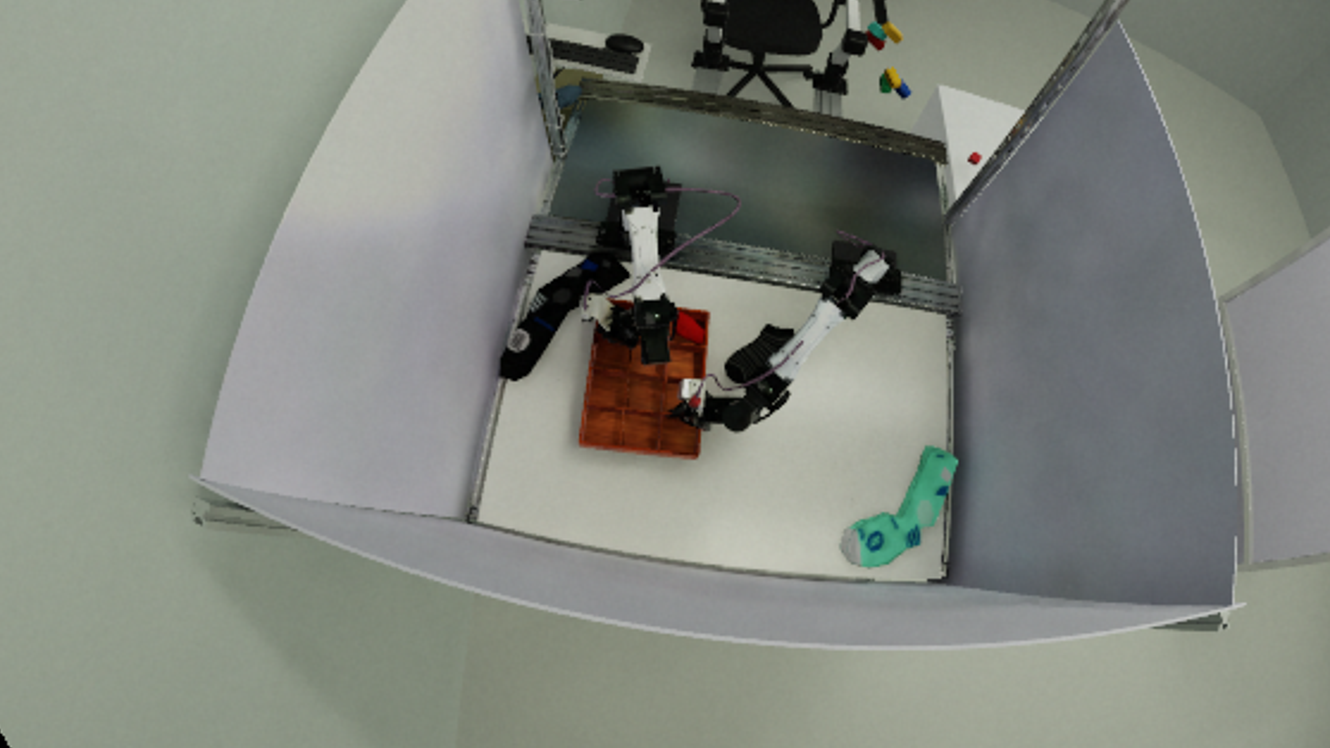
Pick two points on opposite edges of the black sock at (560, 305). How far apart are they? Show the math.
True span ~ 39.3 cm
Edge pixels: (500, 364), (612, 255)
Span in pixels = sqrt((612 - 500)**2 + (364 - 255)**2) = 156 px
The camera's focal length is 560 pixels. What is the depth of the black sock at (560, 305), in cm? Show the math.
Depth = focal length * true span / span in pixels = 560 * 39.3 / 156 = 141.1 cm
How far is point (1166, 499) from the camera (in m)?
0.58
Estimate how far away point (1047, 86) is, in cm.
102.4
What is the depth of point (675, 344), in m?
1.29
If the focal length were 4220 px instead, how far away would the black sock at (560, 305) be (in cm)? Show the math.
Depth = focal length * true span / span in pixels = 4220 * 39.3 / 156 = 1063.1 cm
